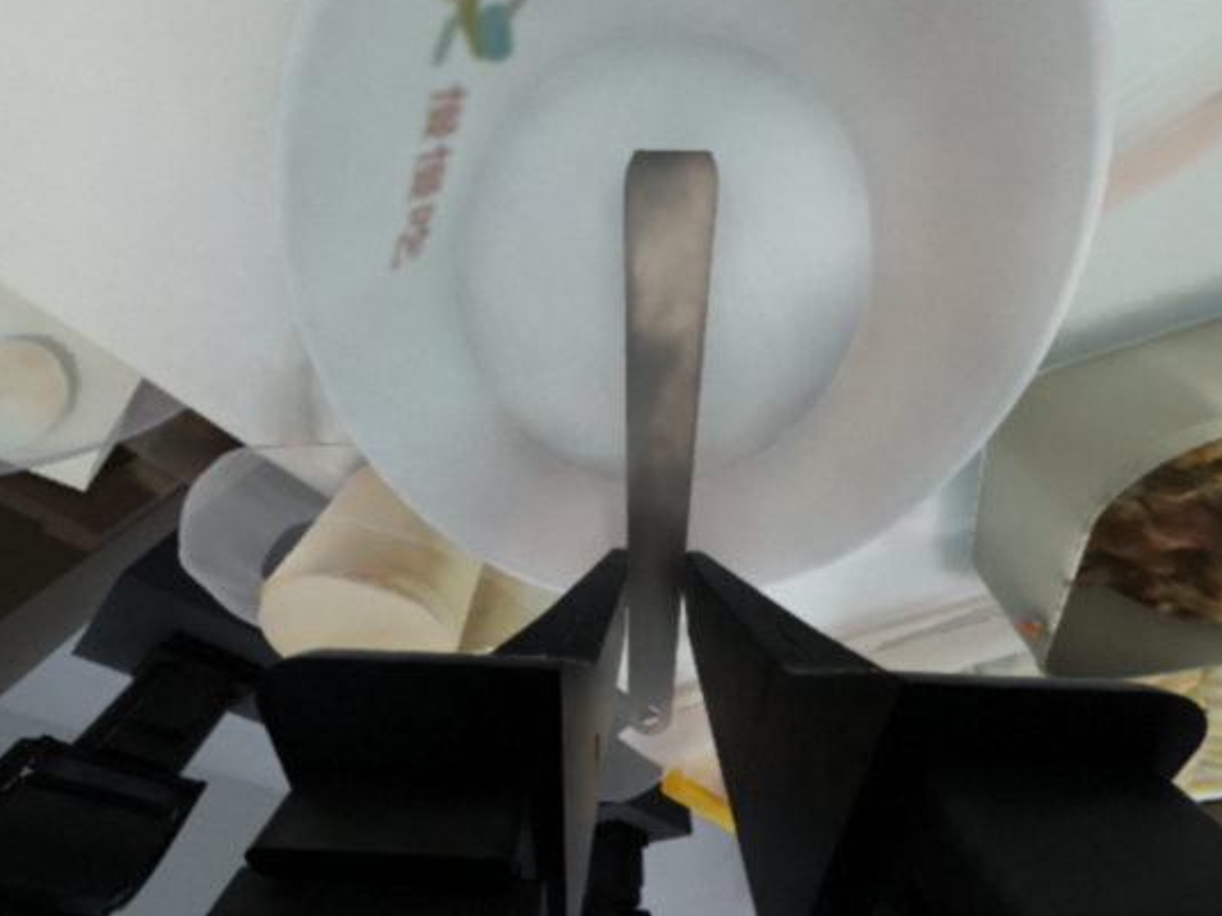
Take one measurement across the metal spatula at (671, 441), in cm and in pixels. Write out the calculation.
Real size: about 13.5 cm
Endpoints: (671, 151), (671, 705)
Size in pixels = 705 - 151 = 554 px
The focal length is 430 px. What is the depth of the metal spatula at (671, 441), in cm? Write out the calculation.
Distance = focal length * real size / size in pixels = 430 * 13.5 / 554 = 10.5 cm
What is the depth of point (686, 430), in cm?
10.5
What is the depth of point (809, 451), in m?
0.129
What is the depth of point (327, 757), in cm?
4.3
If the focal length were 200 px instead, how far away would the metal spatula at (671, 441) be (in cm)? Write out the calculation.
Distance = focal length * real size / size in pixels = 200 * 13.5 / 554 = 4.9 cm
